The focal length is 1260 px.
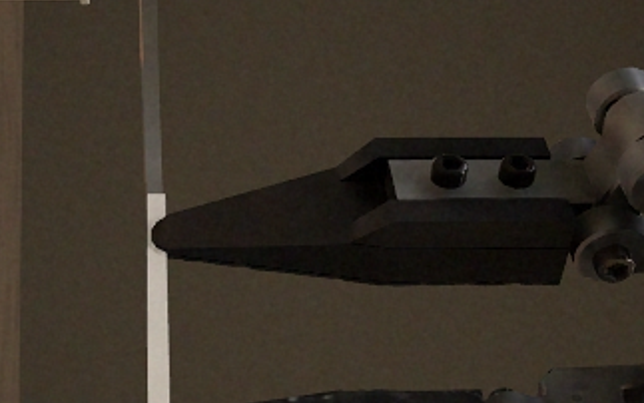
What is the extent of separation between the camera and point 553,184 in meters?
0.191

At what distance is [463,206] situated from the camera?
185 millimetres

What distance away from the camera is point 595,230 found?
0.186 meters

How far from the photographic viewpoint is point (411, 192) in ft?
0.613

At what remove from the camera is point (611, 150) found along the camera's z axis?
0.624 ft

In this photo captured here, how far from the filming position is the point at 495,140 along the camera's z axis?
19.8cm

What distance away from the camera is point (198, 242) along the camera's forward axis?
0.188 m

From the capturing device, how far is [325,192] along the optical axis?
19.3 cm
